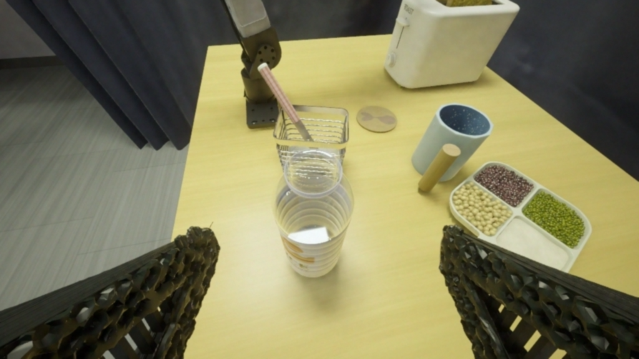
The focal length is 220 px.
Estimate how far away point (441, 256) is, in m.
0.09
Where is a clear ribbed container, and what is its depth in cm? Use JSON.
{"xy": [319, 205], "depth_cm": 16.0}
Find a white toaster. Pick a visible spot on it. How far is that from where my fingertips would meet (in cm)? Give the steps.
Where the fingertips would meet: at (327, 240), depth: about 8.9 cm
White toaster: at (469, 43), depth: about 48.3 cm
Ahead = object depth - fingertip depth = 48.3 - 8.9 = 39.4 cm
Right of the fingertips: about 33.1 cm
Down from the fingertips: about -32.9 cm
Straight-line distance = sqrt(ahead^2 + right^2 + down^2) = sqrt(39.4^2 + 33.1^2 + (-32.9)^2) = 61.1 cm
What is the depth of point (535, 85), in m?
0.72
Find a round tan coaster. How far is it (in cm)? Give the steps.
Position in the image: (377, 120)
Edge pixels: (356, 119), (397, 119)
Apparent size = 397 - 356 = 41 px
Real size: about 9.2 cm
Depth = focal length * real size / apparent size = 220 * 9.2 / 41 = 49.4 cm
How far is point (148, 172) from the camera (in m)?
1.30
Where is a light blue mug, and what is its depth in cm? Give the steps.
Position in the image: (437, 143)
Edge pixels: (426, 128), (466, 162)
Apparent size = sqrt((466 - 426)^2 + (162 - 128)^2) = 52 px
Real size: about 8.2 cm
Depth = focal length * real size / apparent size = 220 * 8.2 / 52 = 34.7 cm
